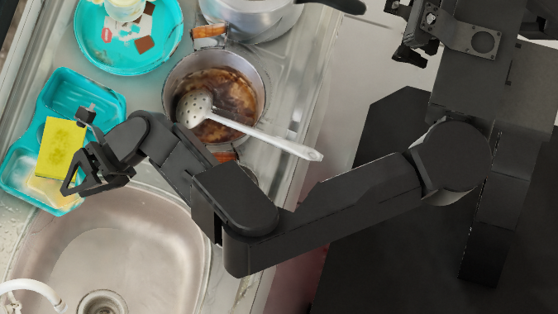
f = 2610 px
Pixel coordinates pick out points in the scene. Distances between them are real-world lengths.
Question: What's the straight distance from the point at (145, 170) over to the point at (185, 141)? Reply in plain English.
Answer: About 0.31 m, straight-line.

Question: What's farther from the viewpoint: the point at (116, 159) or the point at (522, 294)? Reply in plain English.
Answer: The point at (522, 294) is the farther one.

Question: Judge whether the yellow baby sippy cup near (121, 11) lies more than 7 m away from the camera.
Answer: nope

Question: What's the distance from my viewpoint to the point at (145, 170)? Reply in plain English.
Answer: It's about 4.58 m away.

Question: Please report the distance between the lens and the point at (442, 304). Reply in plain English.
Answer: I'd say 5.20 m.

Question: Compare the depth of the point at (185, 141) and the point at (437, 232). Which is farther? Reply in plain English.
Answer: The farther one is the point at (437, 232).

